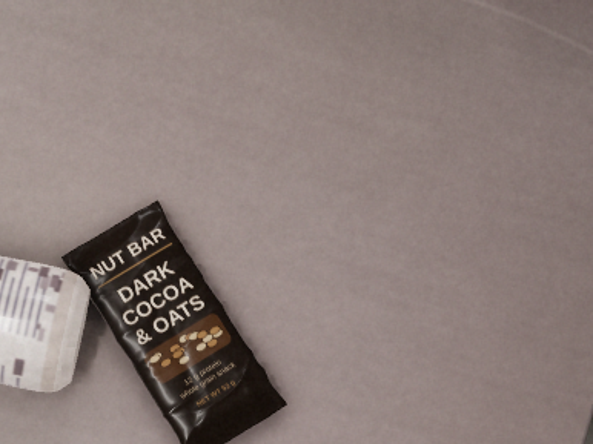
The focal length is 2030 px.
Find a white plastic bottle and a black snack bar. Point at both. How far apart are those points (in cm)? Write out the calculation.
White plastic bottle: pixel (29, 303), depth ≈ 103.7 cm
Black snack bar: pixel (166, 357), depth ≈ 109.3 cm
Difference across the image ≈ 7.7 cm
Depth difference = 109.3 - 103.7 = 5.6 cm
Distance = √(difference across the image² + depth difference²) = √(7.7² + 5.6²) = 9.5 cm
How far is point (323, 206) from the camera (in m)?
1.129
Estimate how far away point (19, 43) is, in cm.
113.1
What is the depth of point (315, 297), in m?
1.120
